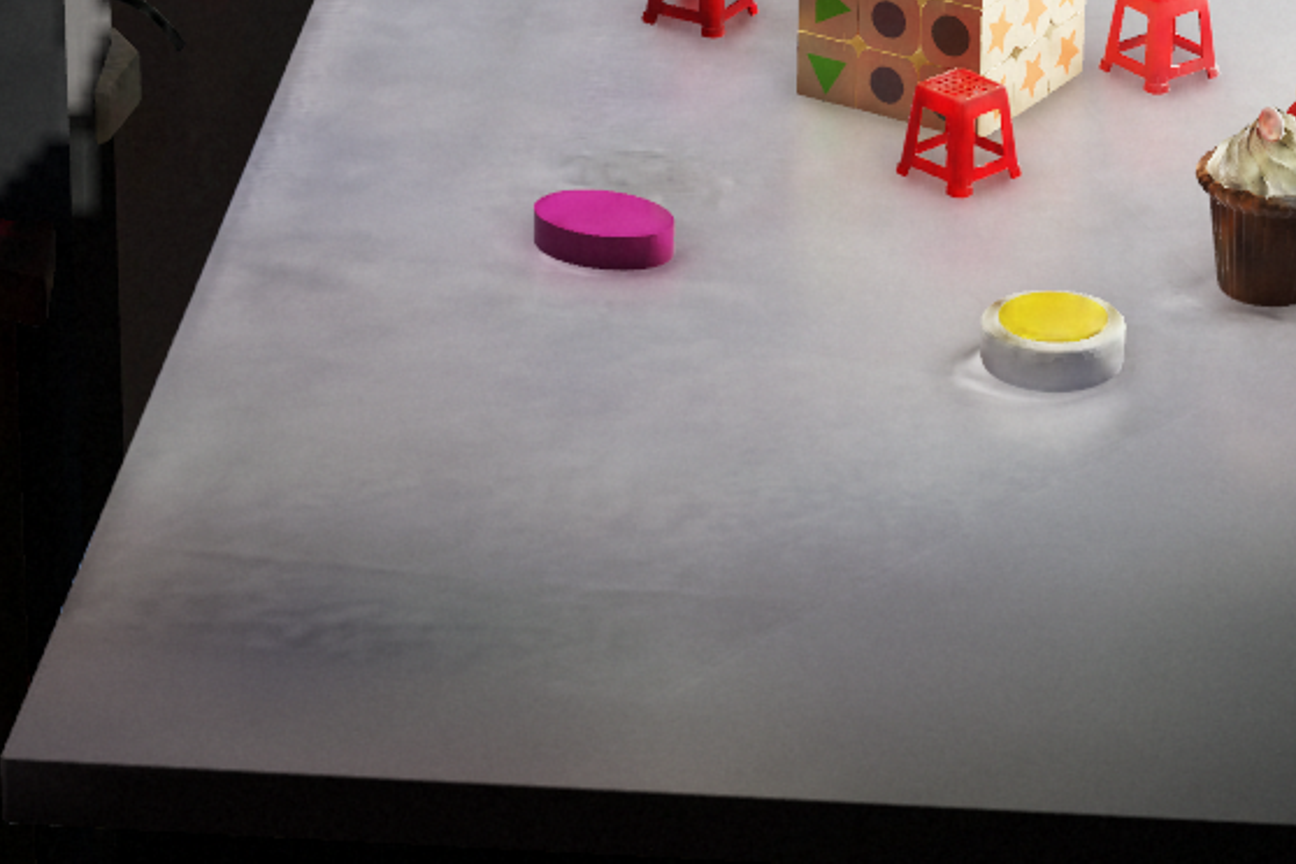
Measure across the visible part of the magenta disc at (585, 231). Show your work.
Actual size ≈ 5.6 cm
Edge pixels: (534, 231), (675, 231)
Apparent size = 675 − 534 = 141 px
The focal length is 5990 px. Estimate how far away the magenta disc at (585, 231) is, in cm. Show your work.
Distance = focal length × actual size / apparent size = 5990 × 5.6 / 141 = 237.9 cm
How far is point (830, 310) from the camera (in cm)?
230.2
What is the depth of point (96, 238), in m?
2.787
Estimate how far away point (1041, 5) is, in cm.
247.6
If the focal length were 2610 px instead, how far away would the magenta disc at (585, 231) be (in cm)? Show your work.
Distance = focal length × actual size / apparent size = 2610 × 5.6 / 141 = 103.7 cm
